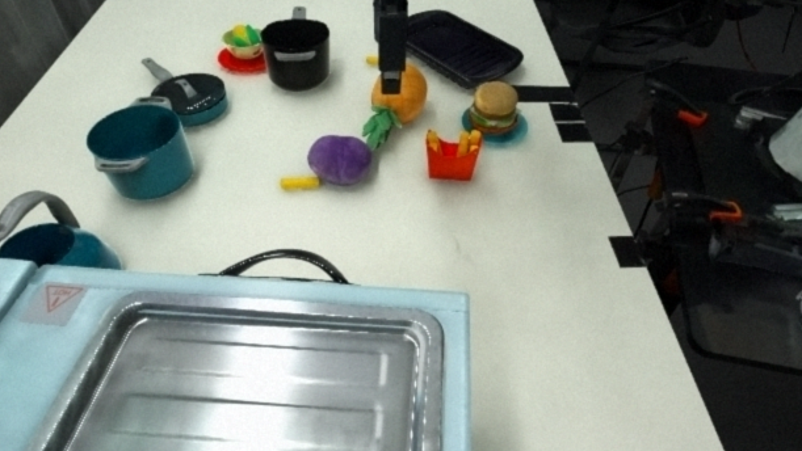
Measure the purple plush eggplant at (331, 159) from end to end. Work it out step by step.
True size: about 8.7 cm
Edges: (307, 158), (371, 163)
Size in the image = sqrt((371 - 307)^2 + (163 - 158)^2) = 64 px
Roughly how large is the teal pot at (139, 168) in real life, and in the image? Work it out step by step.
True size: about 13.6 cm
Edges: (120, 110), (164, 196)
Size in the image = sqrt((164 - 120)^2 + (196 - 110)^2) = 97 px
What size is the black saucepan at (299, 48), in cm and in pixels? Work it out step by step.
True size: about 10.8 cm
Edges: (264, 56), (329, 43)
Size in the image = sqrt((329 - 264)^2 + (56 - 43)^2) = 66 px
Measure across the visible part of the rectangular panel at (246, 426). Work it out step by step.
True size: about 22.8 cm
Edges: (39, 426), (441, 426)
Size in the image = 441 - 39 = 402 px
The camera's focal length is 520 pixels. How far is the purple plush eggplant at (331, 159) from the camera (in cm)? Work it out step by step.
Distance from the camera = focal length * true size / size in the image = 520 * 8.7 / 64 = 70.7 cm
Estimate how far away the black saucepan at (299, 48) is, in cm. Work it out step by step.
Distance from the camera = focal length * true size / size in the image = 520 * 10.8 / 66 = 85.1 cm
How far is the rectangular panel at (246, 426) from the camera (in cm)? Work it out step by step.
Distance from the camera = focal length * true size / size in the image = 520 * 22.8 / 402 = 29.5 cm
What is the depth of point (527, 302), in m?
0.60
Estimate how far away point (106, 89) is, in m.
0.88
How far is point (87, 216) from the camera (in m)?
0.68
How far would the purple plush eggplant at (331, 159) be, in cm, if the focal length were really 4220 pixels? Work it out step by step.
Distance from the camera = focal length * true size / size in the image = 4220 * 8.7 / 64 = 573.7 cm
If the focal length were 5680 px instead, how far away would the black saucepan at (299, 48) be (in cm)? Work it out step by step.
Distance from the camera = focal length * true size / size in the image = 5680 * 10.8 / 66 = 929.5 cm
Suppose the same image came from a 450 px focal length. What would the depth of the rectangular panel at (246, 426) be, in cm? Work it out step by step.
Distance from the camera = focal length * true size / size in the image = 450 * 22.8 / 402 = 25.5 cm
